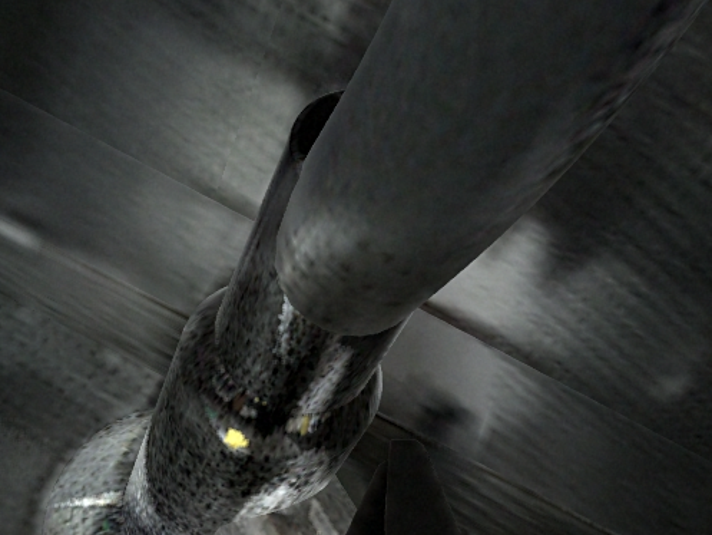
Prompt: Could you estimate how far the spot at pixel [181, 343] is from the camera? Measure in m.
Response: approx. 0.136 m

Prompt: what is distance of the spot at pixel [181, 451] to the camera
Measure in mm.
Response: approx. 140 mm

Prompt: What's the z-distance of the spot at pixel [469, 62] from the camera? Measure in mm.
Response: approx. 71 mm

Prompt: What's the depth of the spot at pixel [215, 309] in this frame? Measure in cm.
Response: approx. 13.5 cm

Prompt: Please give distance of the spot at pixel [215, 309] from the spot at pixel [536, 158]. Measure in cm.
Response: approx. 6.7 cm

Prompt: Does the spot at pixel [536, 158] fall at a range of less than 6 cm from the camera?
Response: no

